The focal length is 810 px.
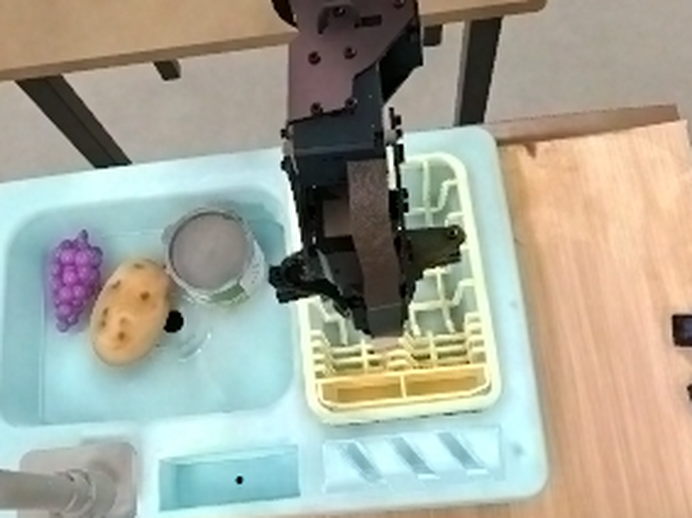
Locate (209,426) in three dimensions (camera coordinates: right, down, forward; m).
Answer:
(-0.091, 0.111, 0.540)

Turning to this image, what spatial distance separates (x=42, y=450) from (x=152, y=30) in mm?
417

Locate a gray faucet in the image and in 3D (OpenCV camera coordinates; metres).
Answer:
(79, 487), at (-0.155, 0.133, 0.471)

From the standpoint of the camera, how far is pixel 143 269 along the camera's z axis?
0.60 meters

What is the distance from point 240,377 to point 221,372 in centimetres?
1.6

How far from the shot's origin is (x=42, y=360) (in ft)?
2.04

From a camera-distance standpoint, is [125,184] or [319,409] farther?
[125,184]

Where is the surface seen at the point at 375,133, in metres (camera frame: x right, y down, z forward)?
(0.011, -0.047, 0.296)

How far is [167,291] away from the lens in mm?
604

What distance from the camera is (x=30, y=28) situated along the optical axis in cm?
77.6

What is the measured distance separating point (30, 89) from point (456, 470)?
2.236ft

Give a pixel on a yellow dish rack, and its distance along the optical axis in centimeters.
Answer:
[407, 399], 52.8 centimeters

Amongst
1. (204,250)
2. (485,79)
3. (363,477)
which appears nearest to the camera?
(363,477)

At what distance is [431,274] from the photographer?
606 mm

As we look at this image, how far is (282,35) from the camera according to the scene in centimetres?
75.6

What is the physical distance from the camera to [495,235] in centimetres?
56.4

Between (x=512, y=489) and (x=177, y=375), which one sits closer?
(x=512, y=489)

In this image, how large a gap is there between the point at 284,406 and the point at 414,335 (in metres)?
0.11

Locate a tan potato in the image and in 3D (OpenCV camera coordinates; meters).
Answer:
(140,287), at (-0.153, 0.021, 0.597)

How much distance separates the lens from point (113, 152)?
1.12 meters
